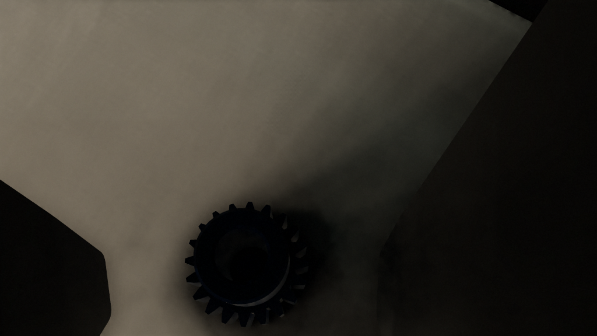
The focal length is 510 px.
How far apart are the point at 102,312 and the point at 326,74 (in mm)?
66

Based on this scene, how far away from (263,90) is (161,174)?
0.094 ft

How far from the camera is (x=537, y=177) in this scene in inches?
1.25

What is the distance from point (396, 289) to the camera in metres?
0.068

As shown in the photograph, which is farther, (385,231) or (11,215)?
(385,231)

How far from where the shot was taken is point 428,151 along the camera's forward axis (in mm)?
108

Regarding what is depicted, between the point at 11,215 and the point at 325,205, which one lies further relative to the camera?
the point at 325,205

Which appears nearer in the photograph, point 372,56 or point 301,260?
point 301,260

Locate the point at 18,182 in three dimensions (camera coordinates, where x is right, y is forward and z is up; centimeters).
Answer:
(-5.8, 10.6, -0.3)

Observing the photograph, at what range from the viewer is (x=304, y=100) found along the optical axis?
11.2cm

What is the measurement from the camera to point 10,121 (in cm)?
11.0

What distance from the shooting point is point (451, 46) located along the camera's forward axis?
11.6 cm

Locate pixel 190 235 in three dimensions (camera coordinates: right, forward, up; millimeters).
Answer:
(-22, 103, -14)

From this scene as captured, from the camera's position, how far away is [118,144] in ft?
0.356

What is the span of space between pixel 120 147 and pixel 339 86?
4.9 centimetres

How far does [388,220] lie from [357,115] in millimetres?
24

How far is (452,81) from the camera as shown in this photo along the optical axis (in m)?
0.113

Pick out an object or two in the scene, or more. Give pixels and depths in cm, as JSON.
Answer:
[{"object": "small gear", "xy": [231, 227], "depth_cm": 8.3}]
